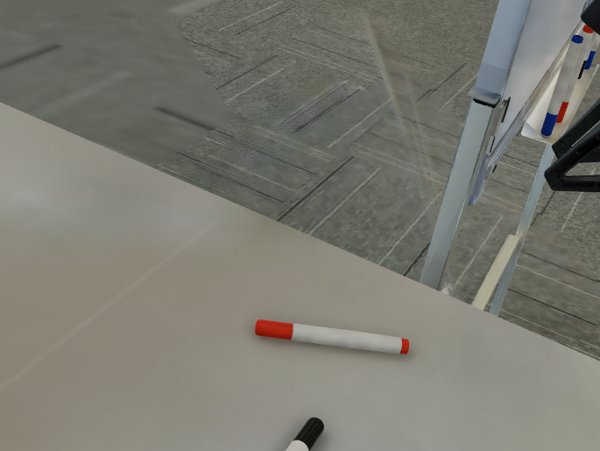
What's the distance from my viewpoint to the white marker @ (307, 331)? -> Maybe 587 mm.
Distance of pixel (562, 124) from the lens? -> Somewhere near 939 mm.
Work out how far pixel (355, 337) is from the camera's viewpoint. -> Approximately 591 mm.
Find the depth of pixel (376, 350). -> Approximately 595 mm.
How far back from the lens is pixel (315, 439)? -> I'd say 510 mm.
